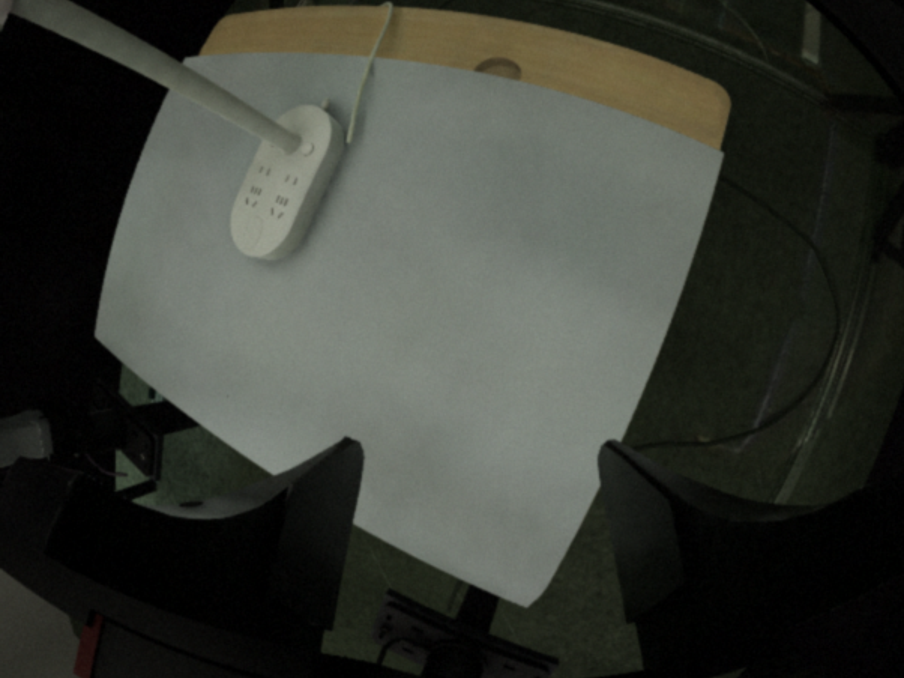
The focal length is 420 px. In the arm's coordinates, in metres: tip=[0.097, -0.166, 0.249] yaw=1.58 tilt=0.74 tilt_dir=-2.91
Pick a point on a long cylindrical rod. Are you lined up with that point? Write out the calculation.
Long cylindrical rod: pixel (304, 133)
Where the gripper would land, going straight down: (532, 372)
Gap right in the image ≈ -0.228 m
Gap up in the image ≈ 0.247 m
Image right, in the arm's axes = (cos(yaw), sin(yaw)) = (cos(1.58), sin(1.58)) = (-0.009, 1.000)
Image up, in the arm's axes = (-sin(yaw), cos(yaw)) = (-1.000, -0.009)
Move = gap right · image right + gap up · image up = -0.228 · (-0.009, 1.000) + 0.247 · (-1.000, -0.009) = (-0.245, -0.230) m
New position = tip + move = (0.097, -0.166) + (-0.245, -0.230) = (-0.148, -0.396) m
Distance to move = √((-0.245)² + (-0.230)²) = 0.336 m
Lined up (within 0.02 m)? 0.336 ≥ 0.02, so no
